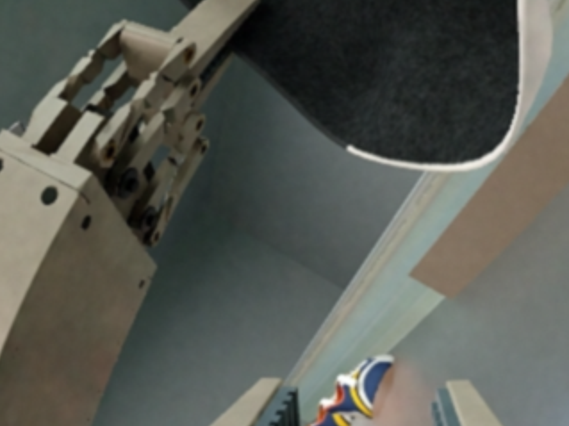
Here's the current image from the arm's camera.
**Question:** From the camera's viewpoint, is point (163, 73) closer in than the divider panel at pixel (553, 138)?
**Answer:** yes

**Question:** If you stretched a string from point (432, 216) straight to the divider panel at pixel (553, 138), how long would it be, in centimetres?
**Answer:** 31.3 centimetres

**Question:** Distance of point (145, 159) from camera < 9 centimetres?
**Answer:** no

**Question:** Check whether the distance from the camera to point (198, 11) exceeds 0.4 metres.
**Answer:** no

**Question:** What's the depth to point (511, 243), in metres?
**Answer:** 0.711 metres

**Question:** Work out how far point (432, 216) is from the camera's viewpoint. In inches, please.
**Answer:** 32.6 inches

